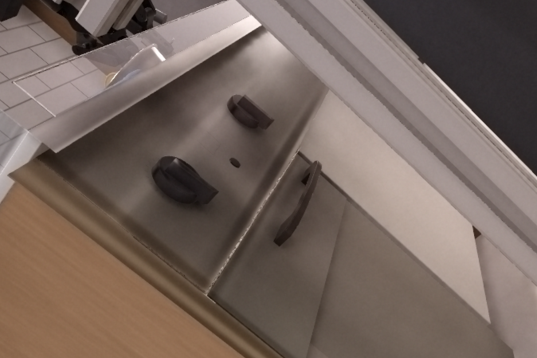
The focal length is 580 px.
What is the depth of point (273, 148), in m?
0.624
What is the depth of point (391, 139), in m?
0.329
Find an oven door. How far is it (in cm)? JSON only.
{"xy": [292, 258], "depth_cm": 50.0}
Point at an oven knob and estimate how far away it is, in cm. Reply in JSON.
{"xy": [246, 108], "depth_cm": 61.0}
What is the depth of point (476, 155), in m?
0.327
